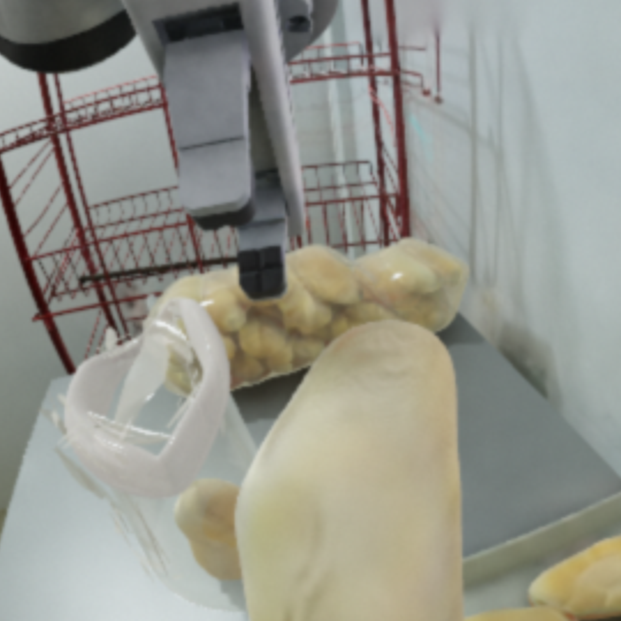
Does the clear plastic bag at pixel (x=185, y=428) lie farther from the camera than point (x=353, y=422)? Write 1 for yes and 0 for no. 1
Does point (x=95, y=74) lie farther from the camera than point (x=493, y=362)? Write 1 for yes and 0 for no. 1
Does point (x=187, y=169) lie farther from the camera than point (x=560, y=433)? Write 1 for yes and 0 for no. 0
